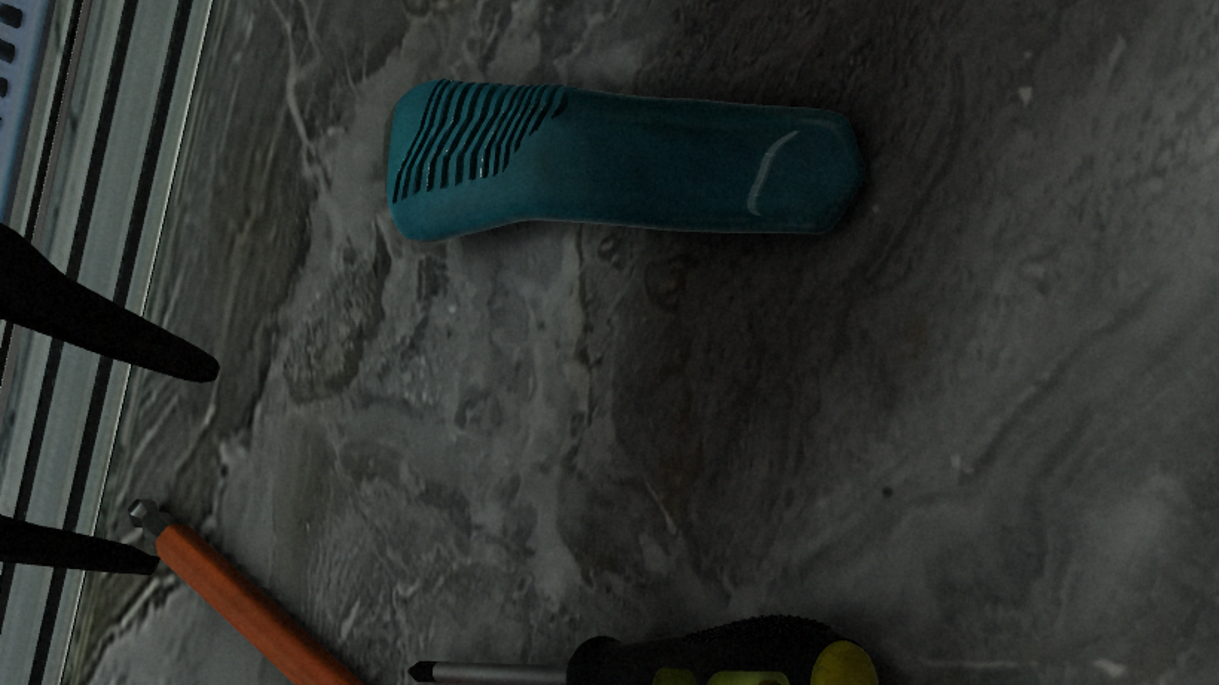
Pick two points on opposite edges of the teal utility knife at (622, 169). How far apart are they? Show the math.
Actual size ≈ 2.9 cm
Edge pixels: (621, 93), (624, 225)
Apparent size = √((624 - 621)² + (225 - 93)²) = 132 px
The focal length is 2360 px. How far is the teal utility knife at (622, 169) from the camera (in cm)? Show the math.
Distance from the camera = focal length × actual size / apparent size = 2360 × 2.9 / 132 = 51.8 cm
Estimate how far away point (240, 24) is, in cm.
64.8
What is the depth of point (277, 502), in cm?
62.3
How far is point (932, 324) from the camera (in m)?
0.465
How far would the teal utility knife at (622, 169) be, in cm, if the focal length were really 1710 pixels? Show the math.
Distance from the camera = focal length × actual size / apparent size = 1710 × 2.9 / 132 = 37.6 cm
